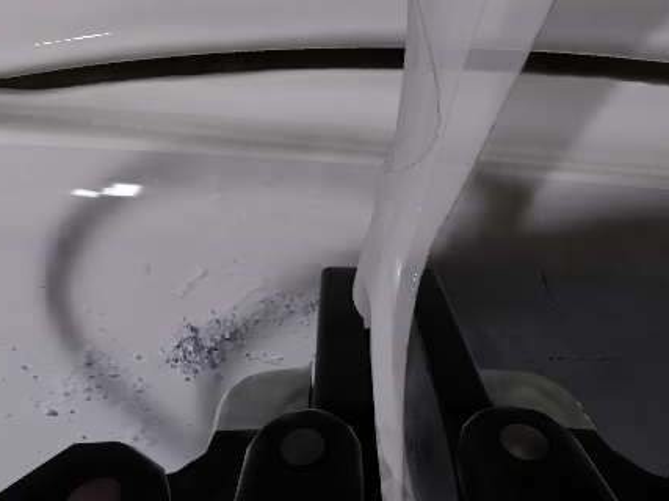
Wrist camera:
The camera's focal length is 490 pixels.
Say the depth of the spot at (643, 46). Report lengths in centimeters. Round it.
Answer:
13 centimetres
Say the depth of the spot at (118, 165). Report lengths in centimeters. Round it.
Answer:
13 centimetres
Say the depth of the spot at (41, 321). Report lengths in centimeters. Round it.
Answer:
15 centimetres
